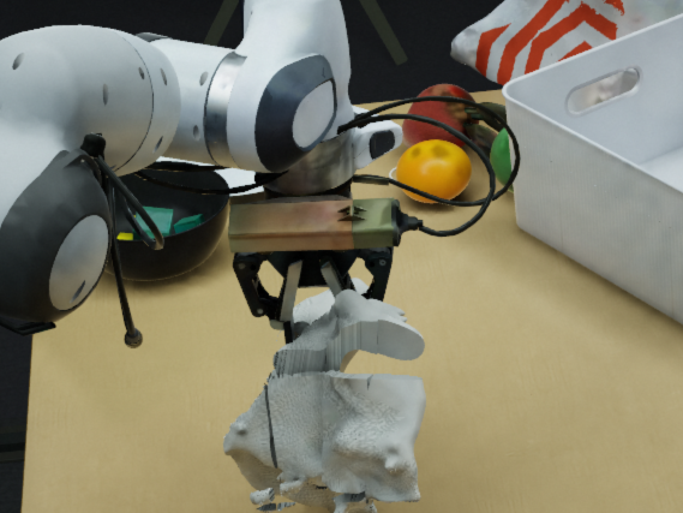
> How far does the camera sit from the light grey cloth seen at (363, 451)?
2.18 metres
> Find the distance between the spot at pixel (270, 160) and the camera.
2.10 metres
> camera to the spot at pixel (133, 279) distance pls
2.74 metres
> quick check: the spot at pixel (103, 189) or the spot at pixel (407, 490) closer to cam?
the spot at pixel (103, 189)
> Which is nearest the camera out of the spot at pixel (528, 55) and the spot at pixel (148, 112)?
the spot at pixel (148, 112)
> What distance is the spot at pixel (676, 505) from the camera at?
2.33 metres
> Roughly how far is the spot at pixel (407, 490) from the light grey cloth seen at (363, 451) in the actual scene?
0.05 metres
